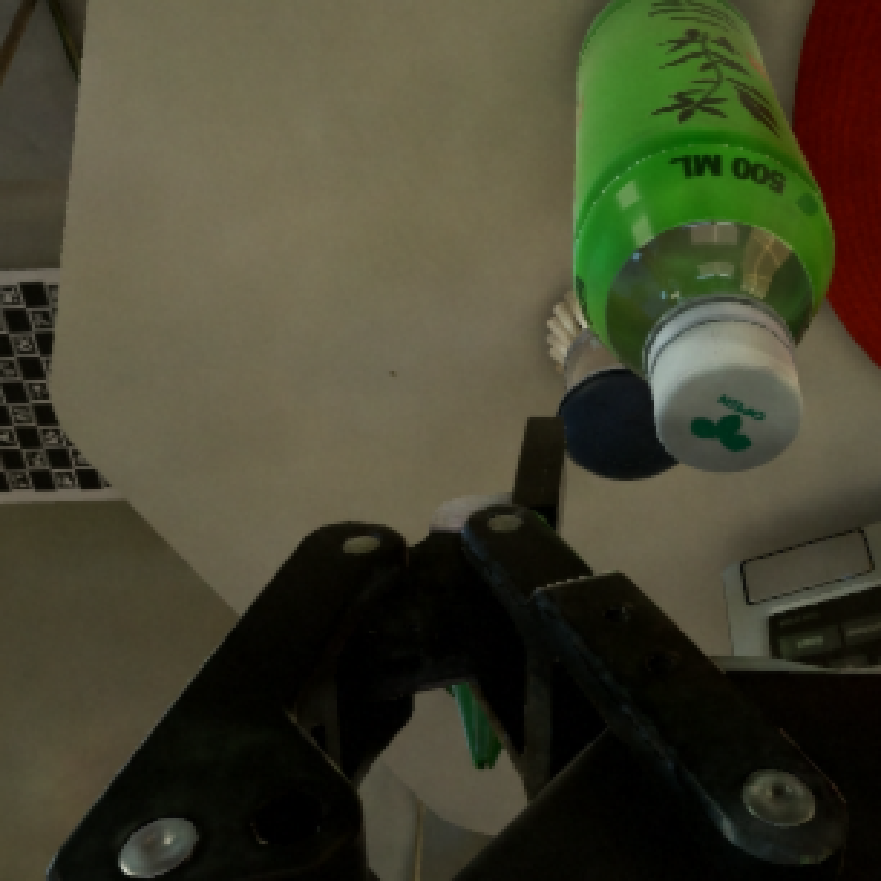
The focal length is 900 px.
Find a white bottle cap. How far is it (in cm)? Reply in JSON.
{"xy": [724, 384], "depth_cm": 17.3}
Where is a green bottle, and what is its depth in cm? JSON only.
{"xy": [701, 162], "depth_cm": 20.1}
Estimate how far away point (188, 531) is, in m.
0.51
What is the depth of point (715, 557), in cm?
51.5
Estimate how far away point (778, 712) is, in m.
0.09
